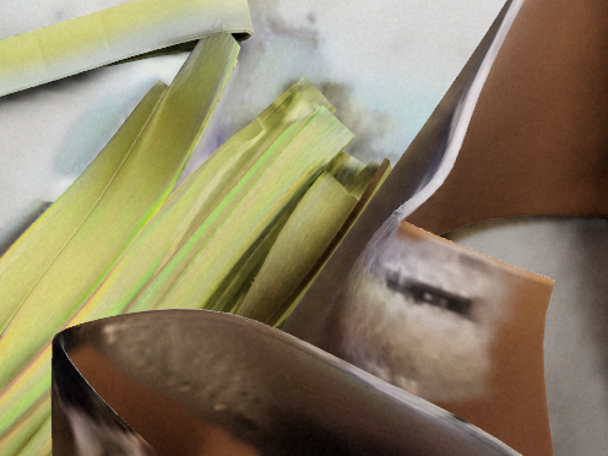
From where this photo was taken, how far away is the spot at pixel (63, 68) in metres? -> 1.43 m
Find the distance between the spot at pixel (135, 367) and the camera. In metres, please. -> 1.13 m
From where this photo was taken, how far away is the spot at pixel (207, 53) in metres? -> 1.44 m
